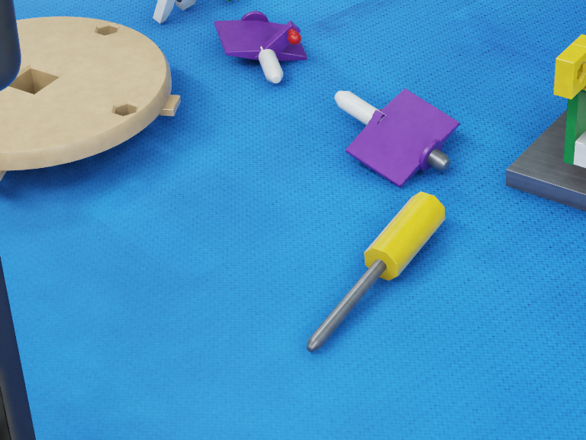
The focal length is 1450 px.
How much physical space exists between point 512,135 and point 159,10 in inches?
7.49

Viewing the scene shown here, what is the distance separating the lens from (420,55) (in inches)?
26.18

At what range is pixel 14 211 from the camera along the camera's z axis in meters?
0.58

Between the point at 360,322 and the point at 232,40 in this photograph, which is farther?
the point at 232,40

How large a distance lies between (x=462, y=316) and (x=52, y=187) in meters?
0.18

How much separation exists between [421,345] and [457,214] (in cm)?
7.9

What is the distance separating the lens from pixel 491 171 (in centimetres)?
58.5

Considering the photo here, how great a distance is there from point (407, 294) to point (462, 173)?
8.2 cm

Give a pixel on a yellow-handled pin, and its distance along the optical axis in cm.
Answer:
(394, 251), 52.2 cm

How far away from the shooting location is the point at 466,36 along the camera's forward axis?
678mm

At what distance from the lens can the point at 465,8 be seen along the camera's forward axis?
27.59 inches

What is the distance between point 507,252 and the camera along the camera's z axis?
21.27 inches

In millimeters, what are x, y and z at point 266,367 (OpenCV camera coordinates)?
(-9, 50, 494)

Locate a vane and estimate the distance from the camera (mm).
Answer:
(405, 134), 586 mm

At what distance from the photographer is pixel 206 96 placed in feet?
2.11

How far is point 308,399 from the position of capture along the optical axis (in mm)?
480

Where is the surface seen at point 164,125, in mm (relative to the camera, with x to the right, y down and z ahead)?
(-55, -41, 626)

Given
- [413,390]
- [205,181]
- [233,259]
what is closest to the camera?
[413,390]
